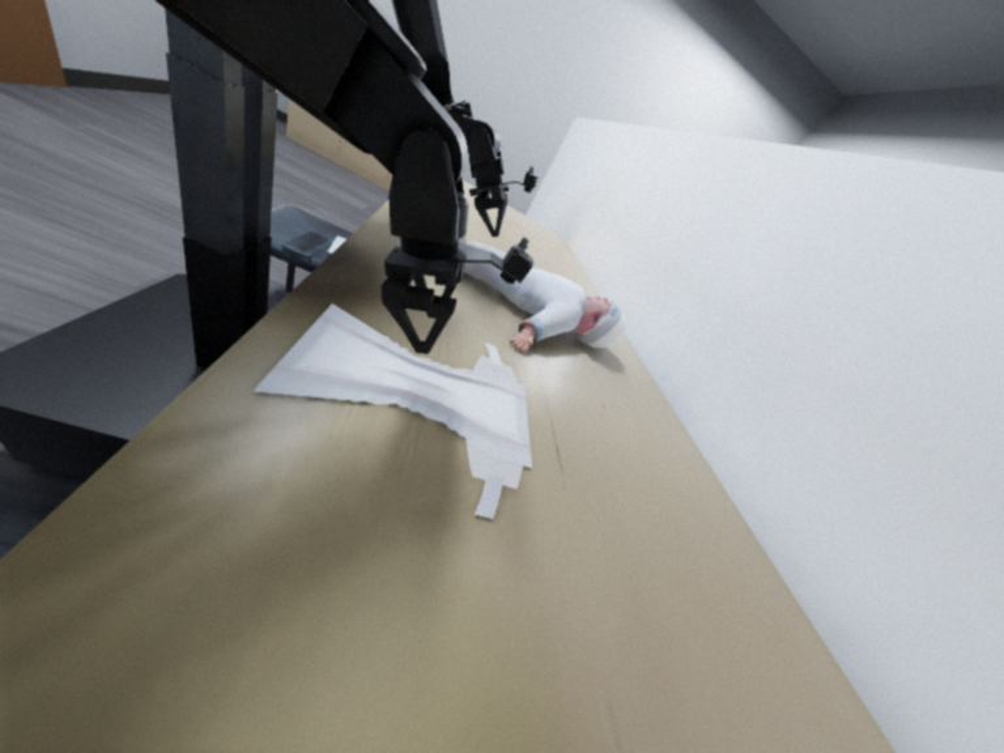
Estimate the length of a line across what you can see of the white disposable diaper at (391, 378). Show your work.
True size ~ 32.9 cm
Edge pixels: (307, 330), (530, 456)
Size in the image = sqrt((530 - 307)**2 + (456 - 330)**2) = 256 px
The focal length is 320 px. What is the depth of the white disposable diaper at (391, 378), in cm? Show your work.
Distance = focal length * true size / size in the image = 320 * 32.9 / 256 = 41.1 cm
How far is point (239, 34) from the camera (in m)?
0.181
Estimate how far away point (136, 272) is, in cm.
119.5
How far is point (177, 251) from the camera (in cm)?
135.9
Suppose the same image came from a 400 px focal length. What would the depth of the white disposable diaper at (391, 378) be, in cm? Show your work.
Distance = focal length * true size / size in the image = 400 * 32.9 / 256 = 51.4 cm
